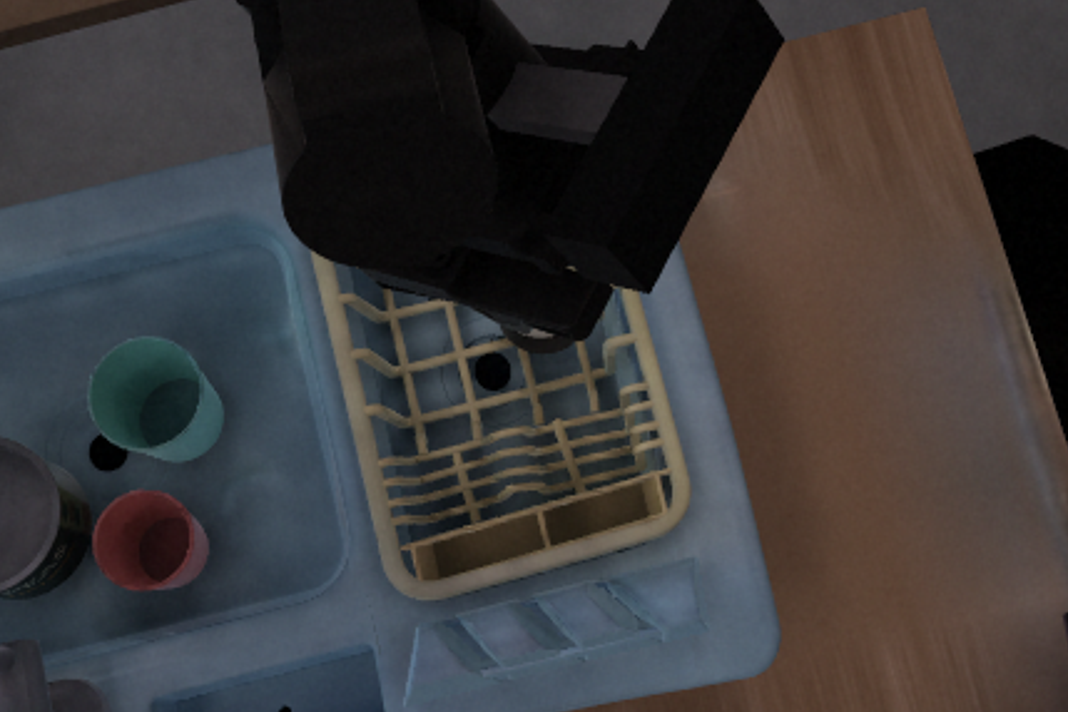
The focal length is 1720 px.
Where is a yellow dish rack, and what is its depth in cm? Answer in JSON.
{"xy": [603, 519], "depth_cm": 75.1}
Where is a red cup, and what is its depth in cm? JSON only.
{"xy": [148, 551], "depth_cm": 76.7}
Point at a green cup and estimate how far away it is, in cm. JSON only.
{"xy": [133, 397], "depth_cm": 76.7}
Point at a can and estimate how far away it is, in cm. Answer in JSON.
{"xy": [78, 519], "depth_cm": 74.9}
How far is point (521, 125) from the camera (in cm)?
51.9
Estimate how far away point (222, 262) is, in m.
0.800
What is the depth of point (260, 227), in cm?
75.2
